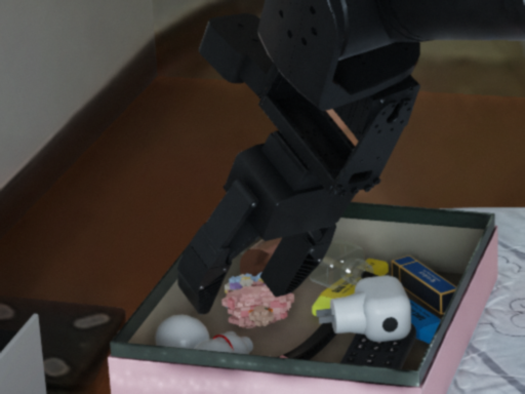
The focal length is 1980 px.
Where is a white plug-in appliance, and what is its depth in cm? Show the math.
Location: (389, 312)
Opposite edges: (330, 308), (411, 308)
Apparent span = 411 - 330 = 81 px
Actual span: about 6.4 cm
Distance from the camera = focal length * actual span / apparent span = 1980 * 6.4 / 81 = 156.4 cm
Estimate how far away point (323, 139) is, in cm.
143.1
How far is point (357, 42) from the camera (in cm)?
127.2
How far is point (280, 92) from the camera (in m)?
1.44
